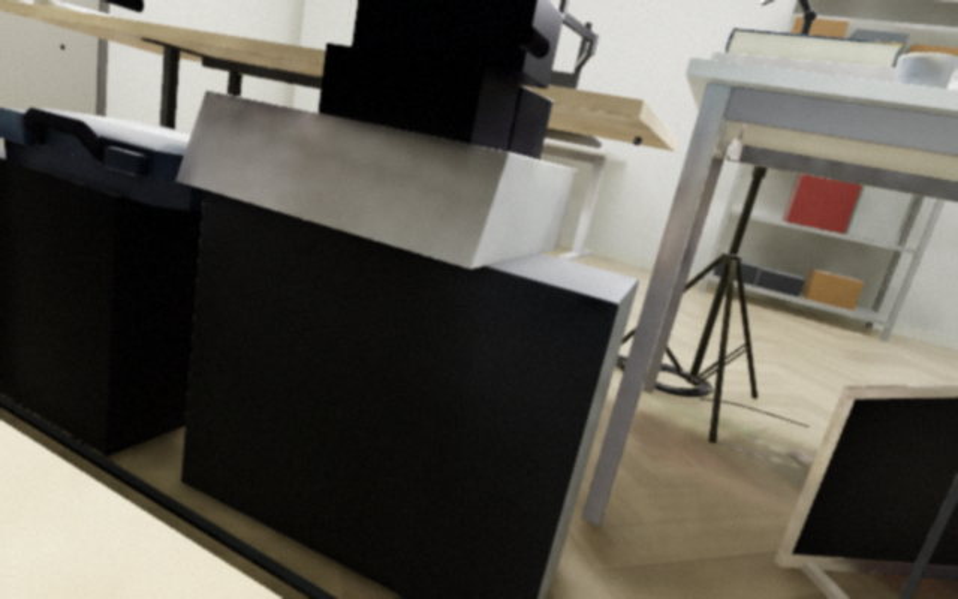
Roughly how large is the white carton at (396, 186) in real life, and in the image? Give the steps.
True span ~ 48.9 cm
Edge pixels: (190, 135), (562, 228)
Span in the image = sqrt((562 - 190)**2 + (228 - 135)**2) = 383 px
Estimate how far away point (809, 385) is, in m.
1.969
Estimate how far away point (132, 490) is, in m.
0.773
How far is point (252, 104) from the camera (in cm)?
67.1
